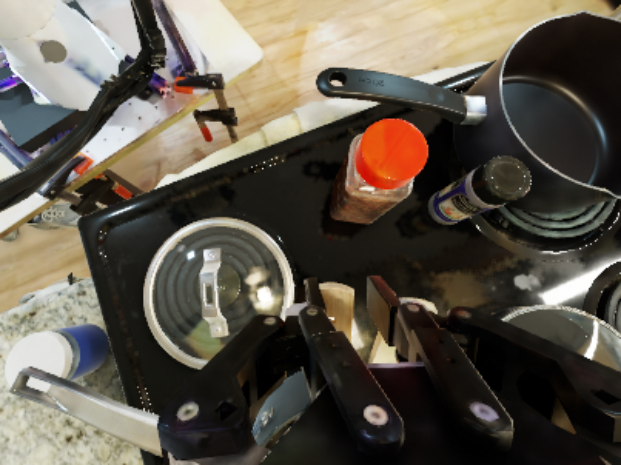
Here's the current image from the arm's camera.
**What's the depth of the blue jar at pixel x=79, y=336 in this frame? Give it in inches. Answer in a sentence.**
The range from the camera to the blue jar at pixel x=79, y=336 is 12.7 inches.

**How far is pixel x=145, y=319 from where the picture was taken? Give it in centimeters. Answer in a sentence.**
In this image, the depth of pixel x=145, y=319 is roughly 33.0 centimeters.

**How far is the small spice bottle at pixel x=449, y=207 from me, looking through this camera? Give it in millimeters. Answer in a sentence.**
The small spice bottle at pixel x=449, y=207 has a depth from the camera of 348 millimeters.

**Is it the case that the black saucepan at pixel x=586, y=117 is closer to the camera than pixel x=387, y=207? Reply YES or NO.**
NO.

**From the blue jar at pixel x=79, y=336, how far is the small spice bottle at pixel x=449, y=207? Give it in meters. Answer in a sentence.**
The vector from the blue jar at pixel x=79, y=336 to the small spice bottle at pixel x=449, y=207 has a length of 0.468 meters.

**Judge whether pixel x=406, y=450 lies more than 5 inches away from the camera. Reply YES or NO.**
NO.

